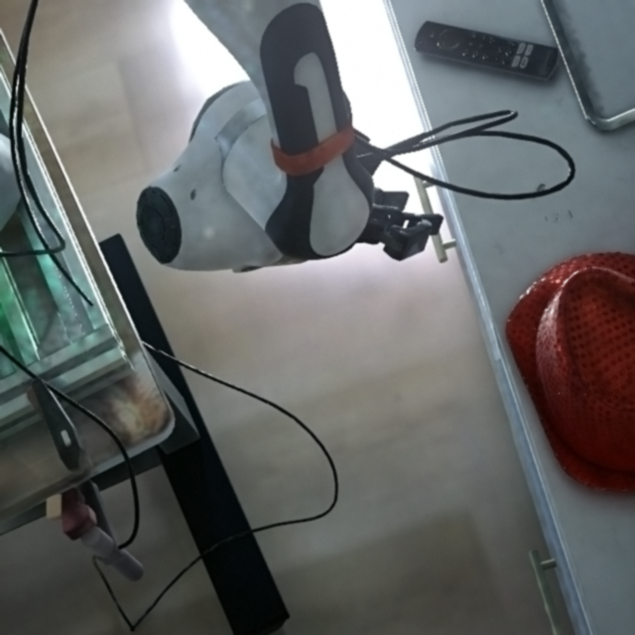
### I'd like the distance from the camera to the black remote control located at (510,50).
165 centimetres

### Depth reading at the spot at (44,342)?
146 centimetres

### Which of the spot at (466,85) or the spot at (235,546) is the shorter distance from the camera?
the spot at (466,85)

